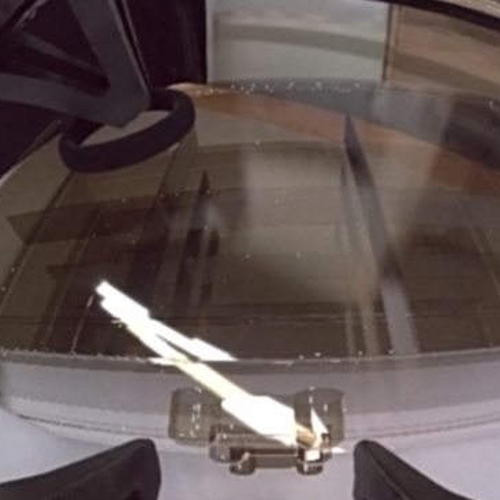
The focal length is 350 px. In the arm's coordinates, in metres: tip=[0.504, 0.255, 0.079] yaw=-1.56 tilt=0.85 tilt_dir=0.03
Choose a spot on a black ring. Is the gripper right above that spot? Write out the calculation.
Black ring: pixel (155, 137)
Spot straight below the gripper: (269, 481)
Error right in the image ≈ -0.026 m
Error up in the image ≈ 0.071 m
Image right, in the arm's axes = (cos(yaw), sin(yaw)) = (cos(-1.56), sin(-1.56)) = (0.011, -1.000)
Image up, in the arm's axes = (-sin(yaw), cos(yaw)) = (1.000, 0.011)
Move = error right * image right + error up * image up = -0.026 * (0.011, -1.000) + 0.071 * (1.000, 0.011) = (0.071, 0.027) m
Target = tip + move = (0.504, 0.255) + (0.071, 0.027) = (0.575, 0.282) m
Length of the move = sqrt(0.071^2 + 0.027^2) = 0.076 m
Lined up (within 0.02 m)? 0.076 >= 0.02, so no
